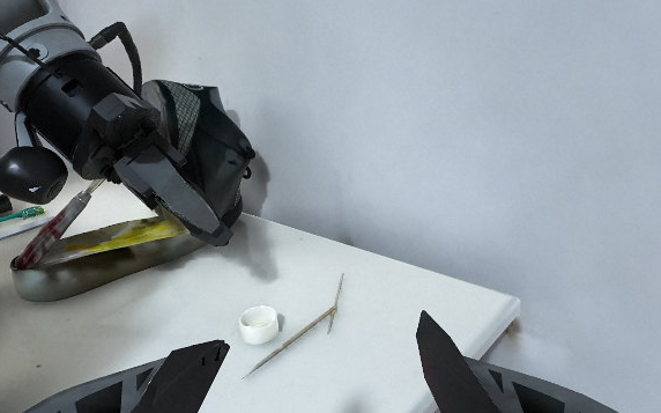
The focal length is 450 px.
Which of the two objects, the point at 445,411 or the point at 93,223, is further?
the point at 93,223

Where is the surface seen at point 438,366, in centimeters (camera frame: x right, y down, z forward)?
(2.5, 3.7, 10.7)

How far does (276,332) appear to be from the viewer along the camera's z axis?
37.3 centimetres

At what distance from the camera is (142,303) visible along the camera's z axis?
0.440 m

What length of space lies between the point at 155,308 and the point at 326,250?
19.0 centimetres

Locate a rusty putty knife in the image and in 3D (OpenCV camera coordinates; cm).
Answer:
[32,258], at (-30.3, 5.3, 45.6)

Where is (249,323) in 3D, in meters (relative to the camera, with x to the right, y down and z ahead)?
(-0.070, 0.099, 0.386)

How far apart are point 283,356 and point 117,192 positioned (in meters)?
0.597

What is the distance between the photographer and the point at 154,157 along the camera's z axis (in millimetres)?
324

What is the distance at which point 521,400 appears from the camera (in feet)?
0.291

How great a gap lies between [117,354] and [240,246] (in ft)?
0.660

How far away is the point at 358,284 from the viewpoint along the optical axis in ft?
1.448

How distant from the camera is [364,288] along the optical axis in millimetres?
433

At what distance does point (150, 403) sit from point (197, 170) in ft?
1.544

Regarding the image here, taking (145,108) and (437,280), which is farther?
(437,280)

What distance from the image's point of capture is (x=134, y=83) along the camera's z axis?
426 mm

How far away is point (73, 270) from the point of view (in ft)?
1.497

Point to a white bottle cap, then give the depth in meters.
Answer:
(258,327), 0.358 meters

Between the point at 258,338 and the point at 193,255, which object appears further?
the point at 193,255
